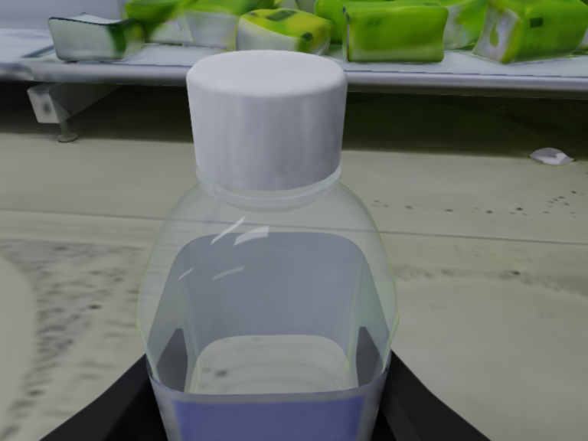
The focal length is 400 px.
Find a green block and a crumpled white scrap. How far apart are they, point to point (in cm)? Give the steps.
Green block: pixel (385, 32), depth ~ 46.2 cm
Crumpled white scrap: pixel (558, 158), depth ~ 52.5 cm
Difference in the image plane ~ 27.8 cm
Depth difference = 52.5 - 46.2 = 6.3 cm
Total distance = sqrt(difference in the image plane**2 + depth difference**2) = sqrt(27.8**2 + 6.3**2) = 28.5 cm
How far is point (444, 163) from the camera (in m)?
0.531
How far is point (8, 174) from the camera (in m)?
0.500
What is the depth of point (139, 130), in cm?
62.9
